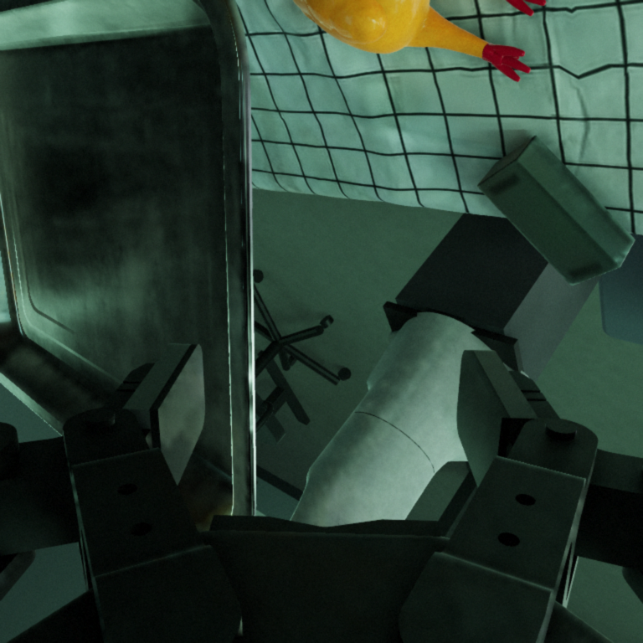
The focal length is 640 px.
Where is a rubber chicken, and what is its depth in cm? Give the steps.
Location: (369, 20)
Endpoints: (298, 6), (524, 51)
Size in pixels = sqrt((524 - 298)^2 + (51 - 6)^2) = 230 px
True size: about 15.7 cm
Distance = focal length * true size / size in pixels = 640 * 15.7 / 230 = 43.7 cm
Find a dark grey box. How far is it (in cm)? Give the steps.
Location: (568, 223)
Endpoints: (503, 157), (611, 271)
Size in pixels = sqrt((611 - 503)^2 + (271 - 157)^2) = 157 px
True size: about 11.6 cm
Distance = focal length * true size / size in pixels = 640 * 11.6 / 157 = 47.3 cm
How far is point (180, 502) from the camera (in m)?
0.08
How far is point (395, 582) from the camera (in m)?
0.08
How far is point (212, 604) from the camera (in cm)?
6.1
